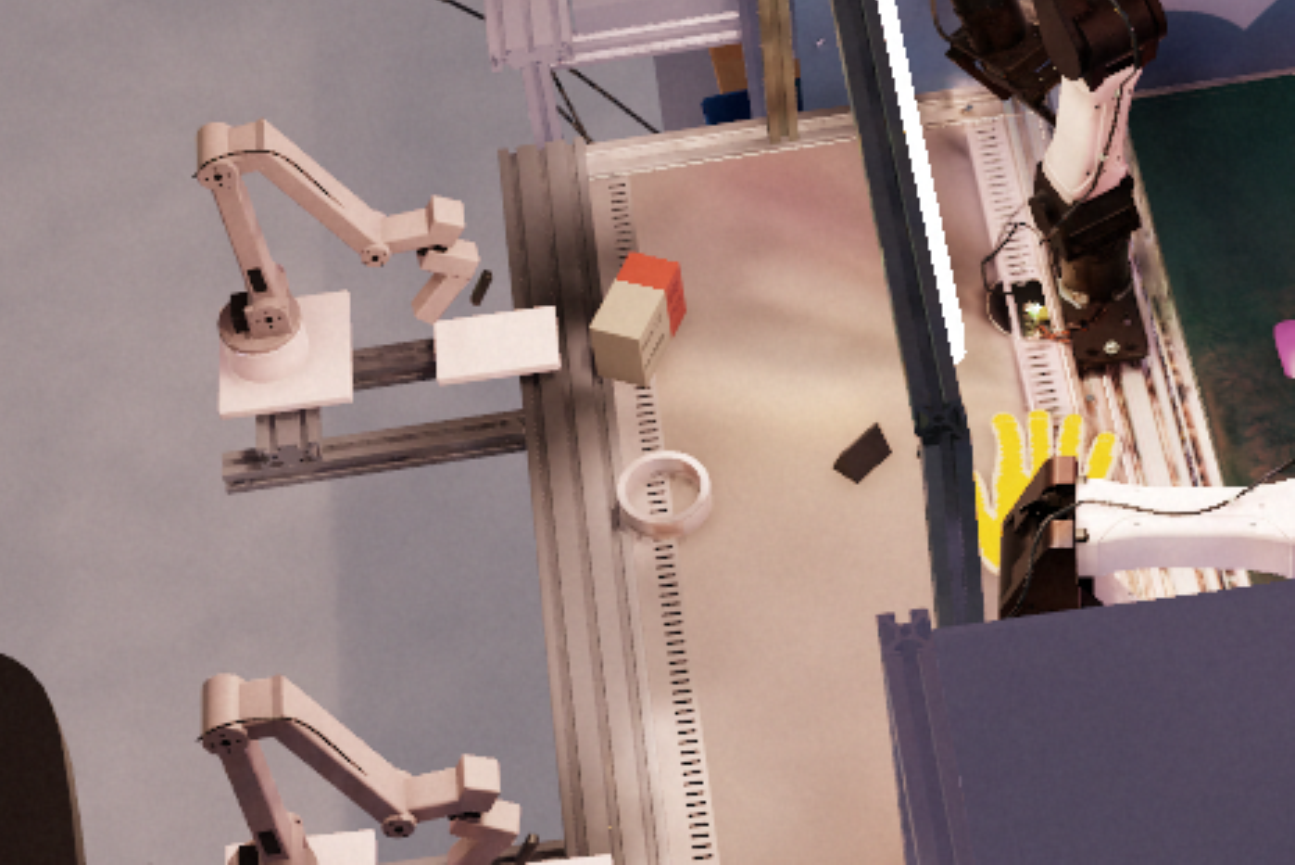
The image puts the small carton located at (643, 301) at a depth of 3.5 meters.
